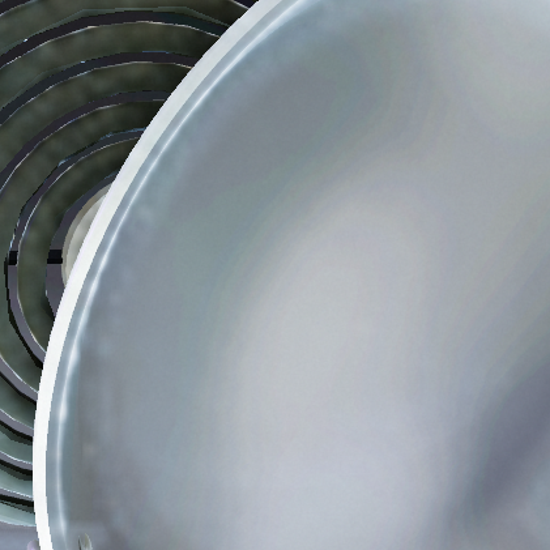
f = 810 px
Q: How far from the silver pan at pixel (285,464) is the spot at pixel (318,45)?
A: 5 inches.
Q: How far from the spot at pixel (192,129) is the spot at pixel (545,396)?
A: 8 inches.
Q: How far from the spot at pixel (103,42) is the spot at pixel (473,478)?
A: 9 inches.
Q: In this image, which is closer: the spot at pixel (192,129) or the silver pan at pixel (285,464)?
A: The spot at pixel (192,129).
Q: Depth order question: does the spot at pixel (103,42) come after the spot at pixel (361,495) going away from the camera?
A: No.
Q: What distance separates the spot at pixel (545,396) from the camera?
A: 13 inches.
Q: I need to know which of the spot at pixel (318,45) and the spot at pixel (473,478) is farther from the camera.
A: The spot at pixel (473,478).
